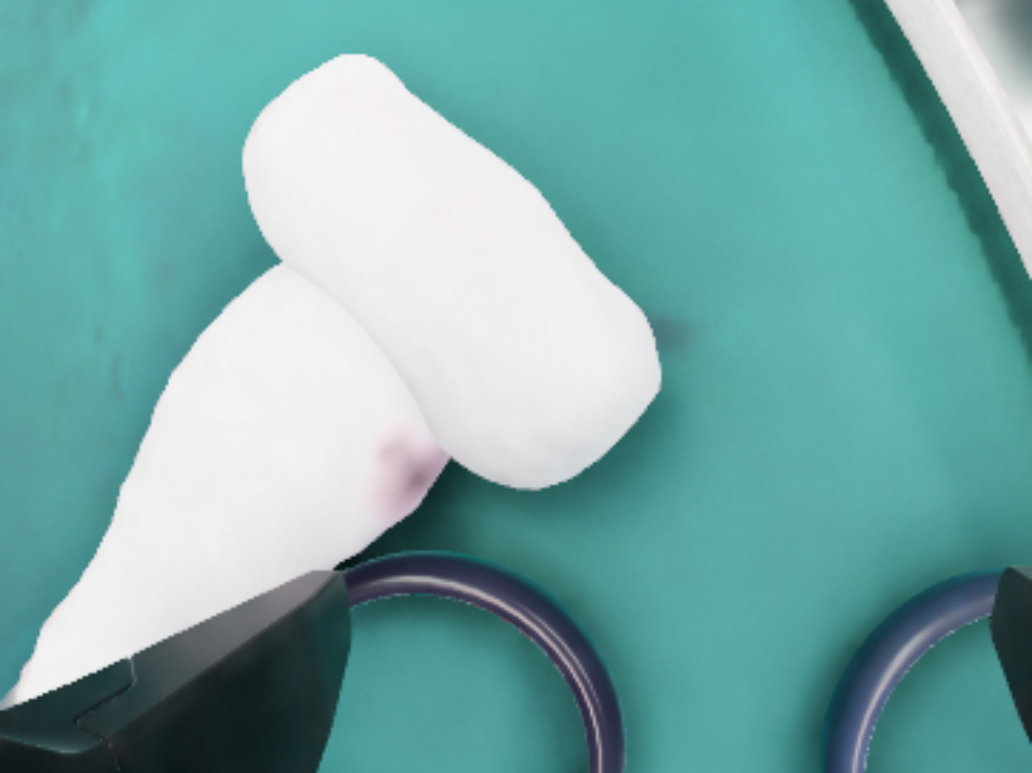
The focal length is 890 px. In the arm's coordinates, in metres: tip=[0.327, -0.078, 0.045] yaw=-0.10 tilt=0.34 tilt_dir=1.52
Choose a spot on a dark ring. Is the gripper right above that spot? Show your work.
Dark ring: pixel (594, 677)
Going straight down, the gripper lands at: (658, 555)
Error right in the picture ≈ -0.013 m
Error up in the picture ≈ -0.022 m
Picture right, in the arm's axes = (cos(yaw), sin(yaw)) = (cos(-0.10), sin(-0.10)) = (0.995, -0.100)
Picture up, in the arm's axes = (-sin(yaw), cos(yaw)) = (0.100, 0.995)
Move = error right · picture right + error up · picture up = -0.013 · (0.995, -0.100) + (-0.022) · (0.100, 0.995) = (-0.015, -0.021) m
New position = tip + move = (0.327, -0.078) + (-0.015, -0.021) = (0.312, -0.099) m
Distance to move = √((-0.015)² + (-0.021)²) = 0.026 m
Lined up (within 0.02 m)? 0.026 ≥ 0.02, so no
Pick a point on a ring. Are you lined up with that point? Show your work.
Ring: pixel (853, 705)
Going straight down, the gripper lands at: (658, 555)
Error right in the picture ≈ 0.039 m
Error up in the picture ≈ -0.029 m
Picture right, in the arm's axes = (cos(yaw), sin(yaw)) = (cos(-0.10), sin(-0.10)) = (0.995, -0.100)
Picture up, in the arm's axes = (-sin(yaw), cos(yaw)) = (0.100, 0.995)
Move = error right · picture right + error up · picture up = 0.039 · (0.995, -0.100) + (-0.029) · (0.100, 0.995) = (0.036, -0.033) m
New position = tip + move = (0.327, -0.078) + (0.036, -0.033) = (0.363, -0.111) m
Distance to move = √(0.036² + (-0.033)²) = 0.049 m
Lined up (within 0.02 m)? 0.049 ≥ 0.02, so no
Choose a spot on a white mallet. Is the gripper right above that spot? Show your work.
White mallet: pixel (380, 258)
Going straight down, the gripper lands at: (658, 555)
Error right in the picture ≈ -0.046 m
Error up in the picture ≈ 0.053 m
Picture right, in the arm's axes = (cos(yaw), sin(yaw)) = (cos(-0.10), sin(-0.10)) = (0.995, -0.100)
Picture up, in the arm's axes = (-sin(yaw), cos(yaw)) = (0.100, 0.995)
Move = error right · picture right + error up · picture up = -0.046 · (0.995, -0.100) + 0.053 · (0.100, 0.995) = (-0.040, 0.057) m
New position = tip + move = (0.327, -0.078) + (-0.040, 0.057) = (0.287, -0.021) m
Distance to move = √((-0.040)² + 0.057²) = 0.070 m
Lined up (within 0.02 m)? 0.070 ≥ 0.02, so no
